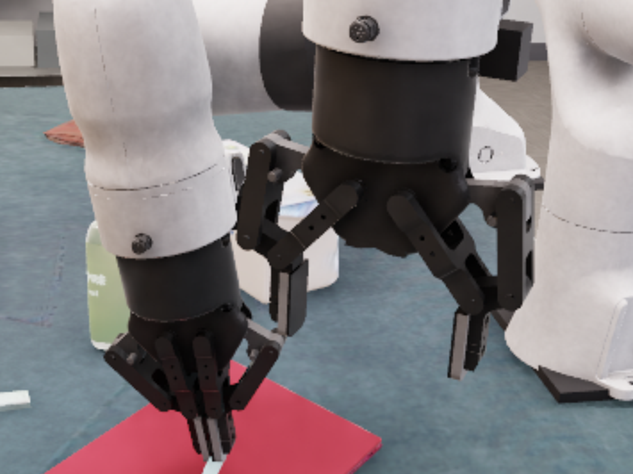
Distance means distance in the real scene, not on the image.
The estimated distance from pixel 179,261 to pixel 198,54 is 12.7 centimeters.
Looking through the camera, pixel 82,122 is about 62.8 centimeters away.
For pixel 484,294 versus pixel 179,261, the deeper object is pixel 179,261.
